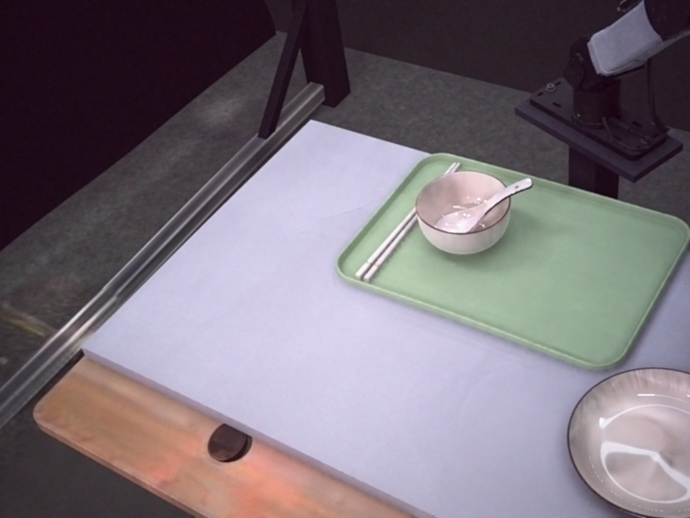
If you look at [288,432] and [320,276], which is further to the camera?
[320,276]

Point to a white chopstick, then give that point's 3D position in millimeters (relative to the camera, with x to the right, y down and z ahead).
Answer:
[395, 243], at (65, -20, 1272)

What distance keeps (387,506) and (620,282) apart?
0.390 meters

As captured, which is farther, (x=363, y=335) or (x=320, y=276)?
(x=320, y=276)

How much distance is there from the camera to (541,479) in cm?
100.9

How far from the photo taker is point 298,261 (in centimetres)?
128.8

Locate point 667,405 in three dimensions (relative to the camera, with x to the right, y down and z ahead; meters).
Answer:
(0.336, 0.152, 1.043)

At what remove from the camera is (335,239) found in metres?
1.308

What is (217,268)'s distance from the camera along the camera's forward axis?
130.0 cm

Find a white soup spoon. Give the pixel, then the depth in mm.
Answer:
(471, 220), 1253 mm

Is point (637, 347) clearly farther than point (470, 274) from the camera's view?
No

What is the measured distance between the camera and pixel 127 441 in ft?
3.756

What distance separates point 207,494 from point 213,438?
7.2cm

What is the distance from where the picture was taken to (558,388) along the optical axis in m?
1.086

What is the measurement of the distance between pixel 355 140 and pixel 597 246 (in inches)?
15.86

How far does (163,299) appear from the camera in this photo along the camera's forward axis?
1274 mm

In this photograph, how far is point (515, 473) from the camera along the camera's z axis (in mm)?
1019

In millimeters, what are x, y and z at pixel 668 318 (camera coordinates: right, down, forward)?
(367, 67, 1135)

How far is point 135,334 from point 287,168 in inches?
13.46
